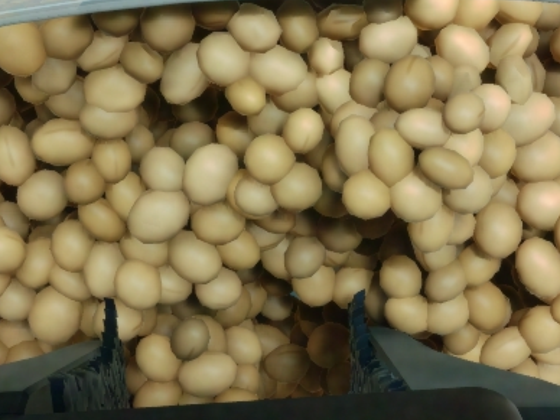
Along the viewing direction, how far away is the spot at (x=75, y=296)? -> about 195 millimetres
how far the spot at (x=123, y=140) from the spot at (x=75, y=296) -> about 26 millimetres
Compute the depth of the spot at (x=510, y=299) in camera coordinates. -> about 205 millimetres
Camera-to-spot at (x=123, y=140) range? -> about 188 millimetres
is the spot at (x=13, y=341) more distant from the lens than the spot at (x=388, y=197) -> yes
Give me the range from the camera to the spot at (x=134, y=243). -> about 192 millimetres
